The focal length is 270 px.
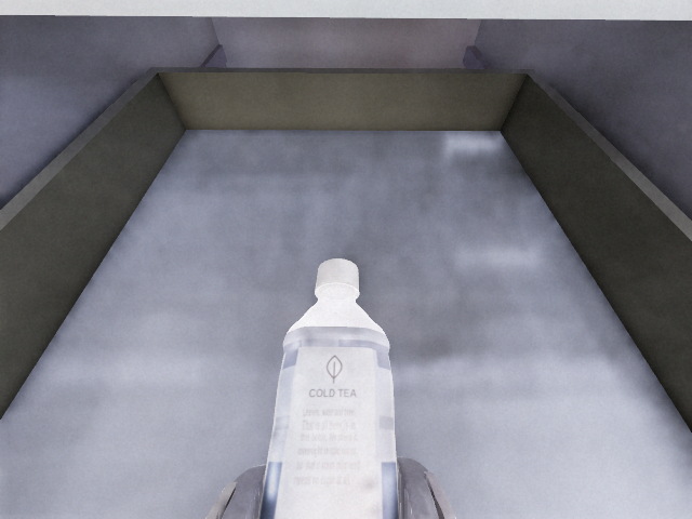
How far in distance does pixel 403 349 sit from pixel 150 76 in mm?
454

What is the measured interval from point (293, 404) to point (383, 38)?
2.359 ft

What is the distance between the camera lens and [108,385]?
0.666 feet

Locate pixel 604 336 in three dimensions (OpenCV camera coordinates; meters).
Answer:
(0.221, 0.066, 0.226)

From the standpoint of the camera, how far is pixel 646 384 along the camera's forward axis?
0.20 meters

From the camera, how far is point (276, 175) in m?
0.35

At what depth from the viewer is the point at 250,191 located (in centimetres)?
33.3

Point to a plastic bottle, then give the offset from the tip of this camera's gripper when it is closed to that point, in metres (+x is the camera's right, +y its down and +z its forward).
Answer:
(346, 385), offset (0.007, -0.050, -0.007)

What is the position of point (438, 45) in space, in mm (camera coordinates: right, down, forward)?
(205, -473, 588)

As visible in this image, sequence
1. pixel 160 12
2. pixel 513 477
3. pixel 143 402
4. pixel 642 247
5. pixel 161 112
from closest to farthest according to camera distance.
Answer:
pixel 160 12 < pixel 513 477 < pixel 143 402 < pixel 642 247 < pixel 161 112

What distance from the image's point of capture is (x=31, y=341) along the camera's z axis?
0.686 ft

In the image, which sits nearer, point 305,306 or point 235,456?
point 235,456

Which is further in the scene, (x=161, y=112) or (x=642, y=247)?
(x=161, y=112)

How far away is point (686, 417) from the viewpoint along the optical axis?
19.0 centimetres

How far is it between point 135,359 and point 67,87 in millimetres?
283

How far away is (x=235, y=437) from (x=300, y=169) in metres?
0.30

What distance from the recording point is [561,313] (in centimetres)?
23.9

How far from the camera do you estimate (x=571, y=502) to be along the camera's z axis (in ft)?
0.54
